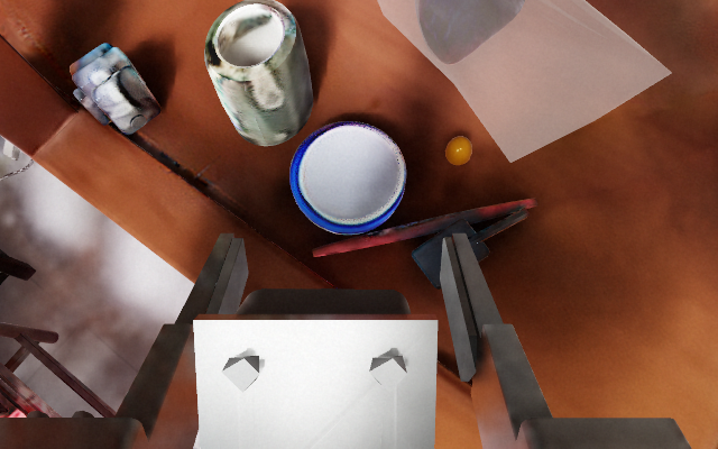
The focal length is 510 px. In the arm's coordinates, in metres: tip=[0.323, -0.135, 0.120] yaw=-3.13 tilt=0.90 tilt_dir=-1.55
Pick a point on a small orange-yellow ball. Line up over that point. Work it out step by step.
Small orange-yellow ball: pixel (456, 148)
Where the gripper would land: (348, 284)
Gap right in the picture ≈ 0.044 m
Gap up in the picture ≈ 0.052 m
Picture right, in the arm's axes = (cos(yaw), sin(yaw)) = (cos(-3.13), sin(-3.13)) = (-1.000, -0.012)
Picture up, in the arm's axes = (-sin(yaw), cos(yaw)) = (0.012, -1.000)
Move = gap right × picture right + gap up × picture up = 0.044 × (-1.000, -0.012) + 0.052 × (0.012, -1.000) = (-0.043, -0.053) m
New position = tip + move = (0.323, -0.135) + (-0.043, -0.053) = (0.280, -0.188) m
Distance to move = √((-0.043)² + (-0.053)²) = 0.068 m
Already lined up (within 0.02 m)? 0.068 ≥ 0.02, so no
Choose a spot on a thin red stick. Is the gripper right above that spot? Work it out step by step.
Thin red stick: pixel (419, 228)
Where the gripper would land: (348, 284)
Gap right in the picture ≈ 0.028 m
Gap up in the picture ≈ 0.021 m
Picture right, in the arm's axes = (cos(yaw), sin(yaw)) = (cos(-3.13), sin(-3.13)) = (-1.000, -0.012)
Picture up, in the arm's axes = (-sin(yaw), cos(yaw)) = (0.012, -1.000)
Move = gap right × picture right + gap up × picture up = 0.028 × (-1.000, -0.012) + 0.021 × (0.012, -1.000) = (-0.028, -0.021) m
New position = tip + move = (0.323, -0.135) + (-0.028, -0.021) = (0.295, -0.156) m
Distance to move = √((-0.028)² + (-0.021)²) = 0.035 m
Lined up (within 0.02 m)? 0.035 ≥ 0.02, so no
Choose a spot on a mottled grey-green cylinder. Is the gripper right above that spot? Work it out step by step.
Mottled grey-green cylinder: pixel (251, 63)
Where the gripper would land: (348, 284)
Gap right in the picture ≈ -0.039 m
Gap up in the picture ≈ 0.086 m
Picture right, in the arm's axes = (cos(yaw), sin(yaw)) = (cos(-3.13), sin(-3.13)) = (-1.000, -0.012)
Picture up, in the arm's axes = (-sin(yaw), cos(yaw)) = (0.012, -1.000)
Move = gap right × picture right + gap up × picture up = -0.039 × (-1.000, -0.012) + 0.086 × (0.012, -1.000) = (0.040, -0.086) m
New position = tip + move = (0.323, -0.135) + (0.040, -0.086) = (0.363, -0.221) m
Distance to move = √(0.040² + (-0.086)²) = 0.095 m
Lined up (within 0.02 m)? 0.095 ≥ 0.02, so no
